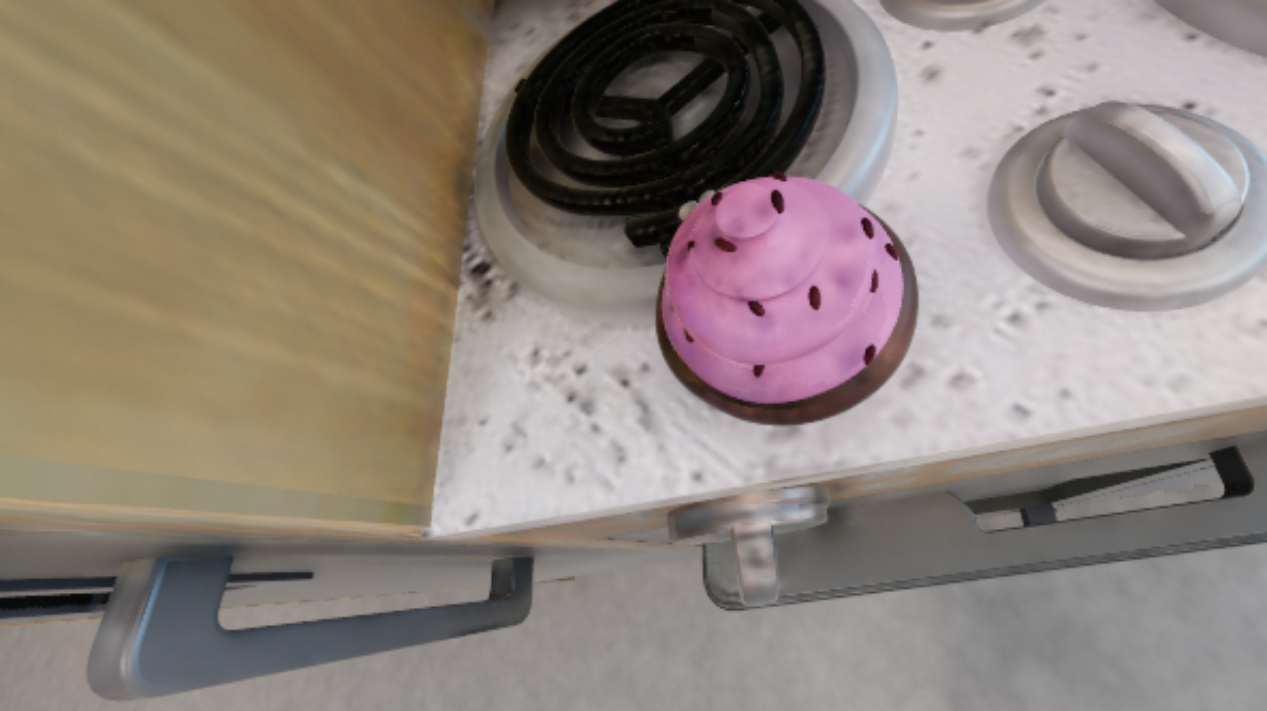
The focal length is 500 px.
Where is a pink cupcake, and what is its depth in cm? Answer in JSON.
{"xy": [751, 340], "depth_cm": 7.8}
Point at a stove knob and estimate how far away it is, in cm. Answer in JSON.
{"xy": [1129, 197], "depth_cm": 10.3}
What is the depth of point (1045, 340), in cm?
10.7
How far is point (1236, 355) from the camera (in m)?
0.097
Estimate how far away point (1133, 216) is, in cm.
10.1
